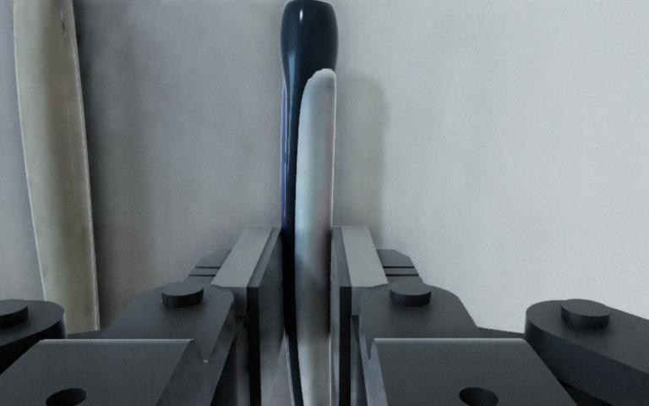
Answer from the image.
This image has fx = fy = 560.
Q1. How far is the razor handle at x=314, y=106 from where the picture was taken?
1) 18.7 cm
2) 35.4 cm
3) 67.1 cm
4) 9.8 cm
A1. 4

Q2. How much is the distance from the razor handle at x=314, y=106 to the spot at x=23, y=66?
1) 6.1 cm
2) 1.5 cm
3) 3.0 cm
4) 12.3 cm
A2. 1

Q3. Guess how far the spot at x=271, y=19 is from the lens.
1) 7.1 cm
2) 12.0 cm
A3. 2

